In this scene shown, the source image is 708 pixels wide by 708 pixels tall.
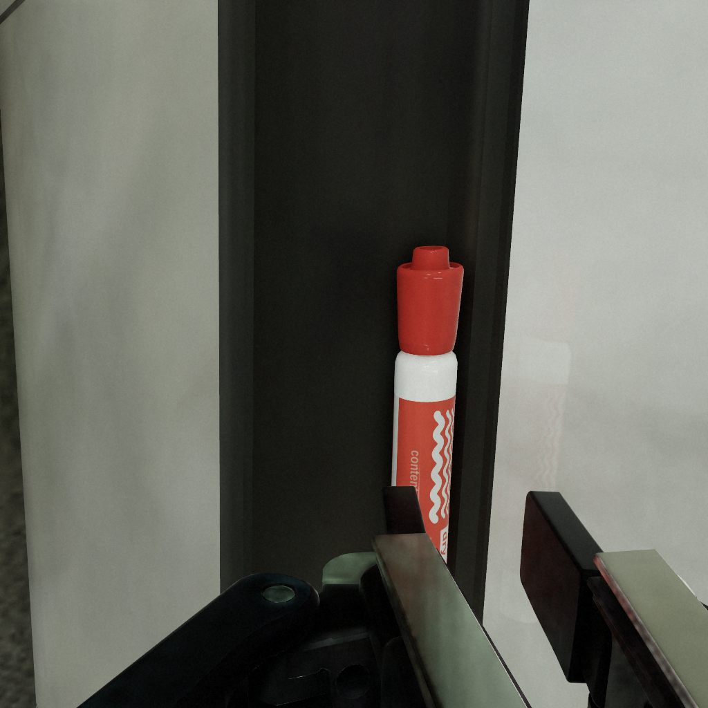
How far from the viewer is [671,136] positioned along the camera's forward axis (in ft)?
0.570

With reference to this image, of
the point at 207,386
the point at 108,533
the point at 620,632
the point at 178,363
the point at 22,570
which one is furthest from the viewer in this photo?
the point at 22,570

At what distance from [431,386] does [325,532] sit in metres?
0.054

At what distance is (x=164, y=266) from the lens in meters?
0.482

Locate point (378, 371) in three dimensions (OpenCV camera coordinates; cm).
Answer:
(0.7, 0.5, 22.8)

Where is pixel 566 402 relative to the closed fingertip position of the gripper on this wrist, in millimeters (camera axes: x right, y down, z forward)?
(31, -26, 38)

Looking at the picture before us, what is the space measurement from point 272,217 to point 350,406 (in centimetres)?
5.9

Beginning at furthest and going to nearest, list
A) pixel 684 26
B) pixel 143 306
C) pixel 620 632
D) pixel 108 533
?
pixel 108 533 > pixel 143 306 > pixel 684 26 > pixel 620 632

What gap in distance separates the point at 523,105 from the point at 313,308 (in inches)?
3.12

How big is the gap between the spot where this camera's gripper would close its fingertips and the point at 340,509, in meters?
0.067

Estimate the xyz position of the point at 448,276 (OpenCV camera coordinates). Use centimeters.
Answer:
(2.5, -2.0, 20.9)

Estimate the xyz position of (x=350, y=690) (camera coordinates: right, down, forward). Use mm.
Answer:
(-1, 52, 121)

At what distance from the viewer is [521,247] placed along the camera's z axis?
0.718 feet

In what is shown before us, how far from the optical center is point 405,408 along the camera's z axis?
220 millimetres

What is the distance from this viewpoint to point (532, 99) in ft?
0.691

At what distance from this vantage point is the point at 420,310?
21.2cm

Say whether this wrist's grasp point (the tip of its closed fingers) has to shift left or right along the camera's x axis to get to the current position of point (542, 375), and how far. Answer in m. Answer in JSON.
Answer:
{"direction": "right", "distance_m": 0.027}

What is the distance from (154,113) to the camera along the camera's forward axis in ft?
1.552

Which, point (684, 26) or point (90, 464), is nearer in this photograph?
point (684, 26)

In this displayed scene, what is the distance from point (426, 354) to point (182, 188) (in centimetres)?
27.2

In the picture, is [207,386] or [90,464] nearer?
[207,386]

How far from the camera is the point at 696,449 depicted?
175mm

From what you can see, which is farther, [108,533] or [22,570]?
[22,570]

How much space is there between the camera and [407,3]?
0.209m

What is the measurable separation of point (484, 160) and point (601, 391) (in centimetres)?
7.0

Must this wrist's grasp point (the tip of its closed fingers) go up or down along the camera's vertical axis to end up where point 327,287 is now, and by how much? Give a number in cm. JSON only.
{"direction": "up", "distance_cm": 5.6}

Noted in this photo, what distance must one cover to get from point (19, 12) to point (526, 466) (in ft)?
2.613
